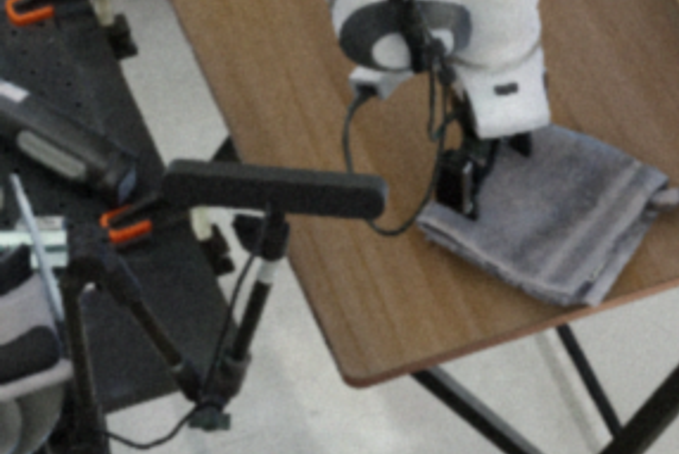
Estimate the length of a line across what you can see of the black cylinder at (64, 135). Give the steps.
True span ~ 4.9 cm
Endpoints: (45, 165), (76, 119)
Apparent span = sqrt((76 - 45)**2 + (165 - 119)**2) = 55 px
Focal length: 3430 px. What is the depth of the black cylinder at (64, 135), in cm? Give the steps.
Distance = focal length * true span / apparent span = 3430 * 4.9 / 55 = 305.6 cm
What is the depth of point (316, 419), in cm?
384.4
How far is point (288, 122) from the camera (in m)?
3.182
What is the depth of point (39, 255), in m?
2.834
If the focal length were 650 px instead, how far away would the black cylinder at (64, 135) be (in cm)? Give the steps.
Distance = focal length * true span / apparent span = 650 * 4.9 / 55 = 57.9 cm
